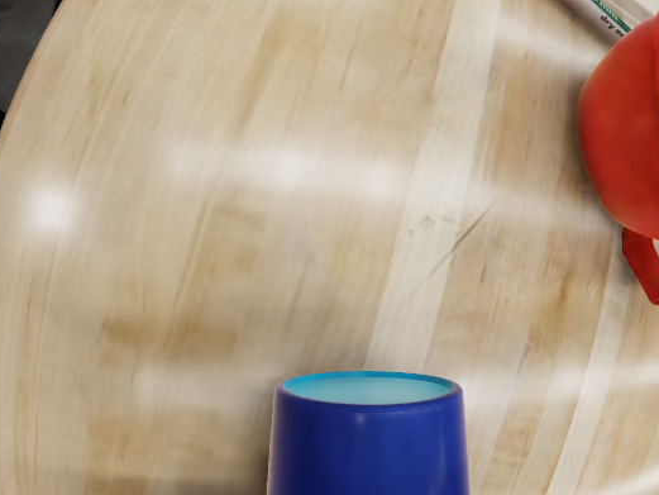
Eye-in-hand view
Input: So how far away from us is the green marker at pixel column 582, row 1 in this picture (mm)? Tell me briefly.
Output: Approximately 187 mm.
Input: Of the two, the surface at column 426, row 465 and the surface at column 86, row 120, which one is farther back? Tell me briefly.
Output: The surface at column 86, row 120 is deeper.
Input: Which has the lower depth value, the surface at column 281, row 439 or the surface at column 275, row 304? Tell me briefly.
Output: The nearer one is the surface at column 281, row 439.
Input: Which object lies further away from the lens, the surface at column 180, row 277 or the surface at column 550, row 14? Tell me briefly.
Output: It would be the surface at column 550, row 14.
